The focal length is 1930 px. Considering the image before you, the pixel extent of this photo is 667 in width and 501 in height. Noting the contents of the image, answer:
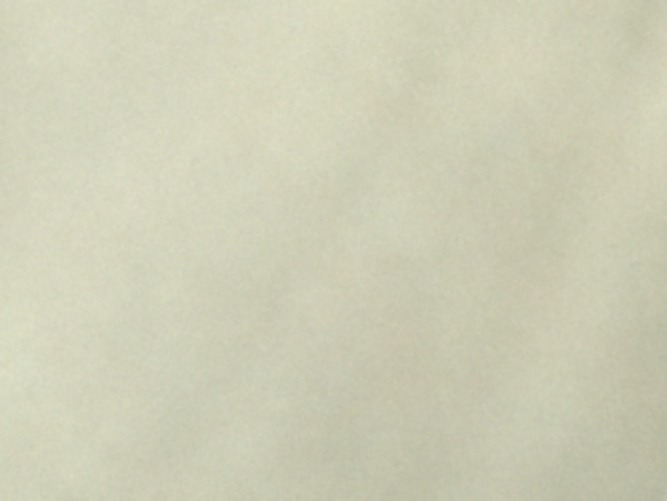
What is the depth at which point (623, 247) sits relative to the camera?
0.348 metres

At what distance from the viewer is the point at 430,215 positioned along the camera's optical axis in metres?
0.346

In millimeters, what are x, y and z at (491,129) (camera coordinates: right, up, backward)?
(27, 21, -342)

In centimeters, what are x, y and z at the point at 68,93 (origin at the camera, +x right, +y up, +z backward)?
(-4.7, 2.8, -33.9)

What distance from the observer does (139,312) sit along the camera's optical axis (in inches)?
13.79

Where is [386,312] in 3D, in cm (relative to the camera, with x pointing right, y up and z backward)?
(0.9, -1.1, -35.1)

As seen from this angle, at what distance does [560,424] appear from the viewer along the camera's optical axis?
0.357 metres

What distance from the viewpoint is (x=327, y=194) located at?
345 mm

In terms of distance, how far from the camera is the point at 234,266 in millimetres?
348

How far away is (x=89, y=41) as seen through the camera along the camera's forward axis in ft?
1.105

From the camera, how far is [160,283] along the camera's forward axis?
13.74 inches

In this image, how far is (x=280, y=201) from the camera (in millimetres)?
345
